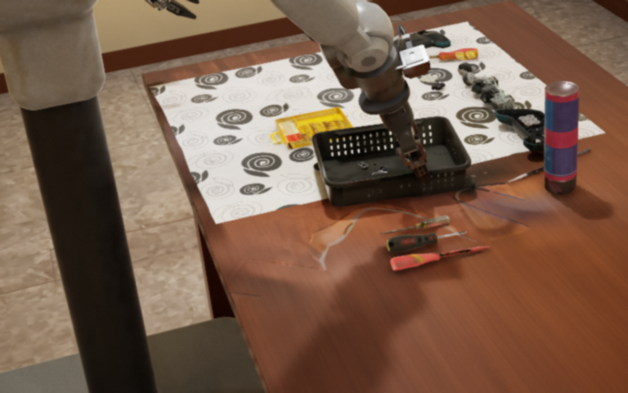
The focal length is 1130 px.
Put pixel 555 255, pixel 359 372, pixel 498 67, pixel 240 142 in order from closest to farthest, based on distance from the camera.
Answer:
pixel 359 372
pixel 555 255
pixel 240 142
pixel 498 67

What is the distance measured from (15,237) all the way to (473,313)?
86.58 inches

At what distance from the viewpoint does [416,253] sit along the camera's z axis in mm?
1729

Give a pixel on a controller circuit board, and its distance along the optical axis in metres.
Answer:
(483, 83), 2.186 metres

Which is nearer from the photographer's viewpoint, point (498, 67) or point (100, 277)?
point (100, 277)

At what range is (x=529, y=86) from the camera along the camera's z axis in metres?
2.203

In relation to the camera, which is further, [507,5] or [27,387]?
[507,5]

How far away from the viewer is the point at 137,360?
2131 mm

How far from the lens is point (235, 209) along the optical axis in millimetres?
1896

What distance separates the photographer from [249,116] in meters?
2.201

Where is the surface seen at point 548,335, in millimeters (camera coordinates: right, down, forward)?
(315, 186, 1526)

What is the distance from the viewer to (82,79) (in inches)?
70.40

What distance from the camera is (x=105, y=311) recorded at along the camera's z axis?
2.047m

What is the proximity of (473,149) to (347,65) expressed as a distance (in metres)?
0.444

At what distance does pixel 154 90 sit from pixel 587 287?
3.577 ft

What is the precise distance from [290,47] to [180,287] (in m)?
0.931

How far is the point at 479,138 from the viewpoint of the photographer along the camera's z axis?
2.033 metres

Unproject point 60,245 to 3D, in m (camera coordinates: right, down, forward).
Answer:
(-0.445, 0.085, 1.989)

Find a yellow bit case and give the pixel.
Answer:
(325, 119)
